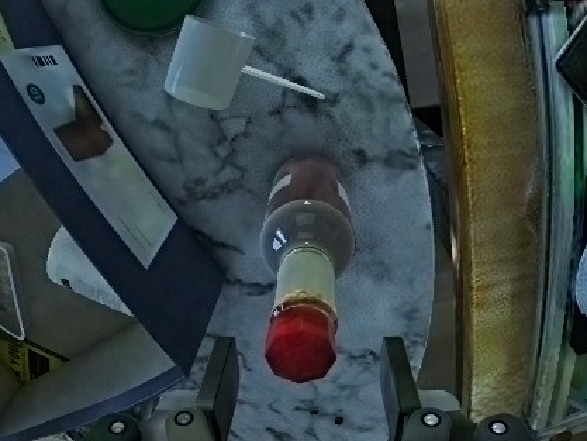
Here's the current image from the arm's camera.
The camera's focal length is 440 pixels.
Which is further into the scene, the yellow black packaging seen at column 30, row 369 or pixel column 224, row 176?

The yellow black packaging seen at column 30, row 369

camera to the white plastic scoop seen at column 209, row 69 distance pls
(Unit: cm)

23.8 centimeters

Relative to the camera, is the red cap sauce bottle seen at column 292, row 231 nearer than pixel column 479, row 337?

Yes

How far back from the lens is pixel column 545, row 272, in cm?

34.5 centimeters

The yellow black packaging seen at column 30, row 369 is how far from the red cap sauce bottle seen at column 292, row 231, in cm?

38.0 centimeters

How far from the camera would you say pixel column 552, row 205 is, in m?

0.308 meters

